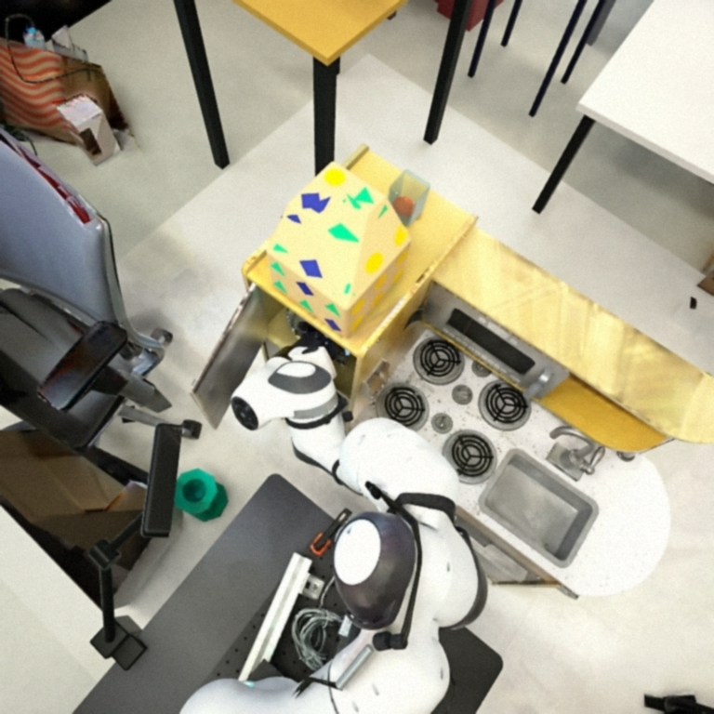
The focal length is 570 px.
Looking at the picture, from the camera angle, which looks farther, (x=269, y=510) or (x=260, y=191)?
(x=260, y=191)

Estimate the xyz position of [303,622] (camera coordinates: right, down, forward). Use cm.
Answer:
(-10.4, 51.6, 110.6)

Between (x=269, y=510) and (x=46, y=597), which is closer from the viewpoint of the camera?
(x=269, y=510)

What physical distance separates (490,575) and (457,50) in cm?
181.6

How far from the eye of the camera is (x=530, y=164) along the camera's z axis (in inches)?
97.57

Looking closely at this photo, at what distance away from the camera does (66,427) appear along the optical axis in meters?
1.41

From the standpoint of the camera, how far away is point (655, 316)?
87.83 inches

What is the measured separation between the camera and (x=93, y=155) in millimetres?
2298

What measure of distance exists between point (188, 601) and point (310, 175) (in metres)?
1.78

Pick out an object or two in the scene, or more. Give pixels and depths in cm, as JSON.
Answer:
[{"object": "green octagonal holder", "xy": [195, 493], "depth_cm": 174.9}, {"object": "white carton", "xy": [87, 131], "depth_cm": 219.9}, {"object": "paper bag", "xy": [33, 105], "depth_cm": 222.0}, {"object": "large beige box", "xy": [337, 257], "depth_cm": 90.5}, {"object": "door", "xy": [211, 382], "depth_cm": 104.8}, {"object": "grey cable", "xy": [310, 653], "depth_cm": 106.9}]

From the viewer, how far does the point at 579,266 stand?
2.30 meters

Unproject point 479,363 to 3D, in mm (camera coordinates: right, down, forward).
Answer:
(319, 18, 1484)

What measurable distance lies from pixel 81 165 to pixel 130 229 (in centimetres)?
38.4

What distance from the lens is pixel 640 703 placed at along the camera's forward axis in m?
1.73

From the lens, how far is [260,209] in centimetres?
231.1

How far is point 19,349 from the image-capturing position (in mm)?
1482

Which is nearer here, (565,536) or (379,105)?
(565,536)

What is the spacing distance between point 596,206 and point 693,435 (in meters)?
1.66
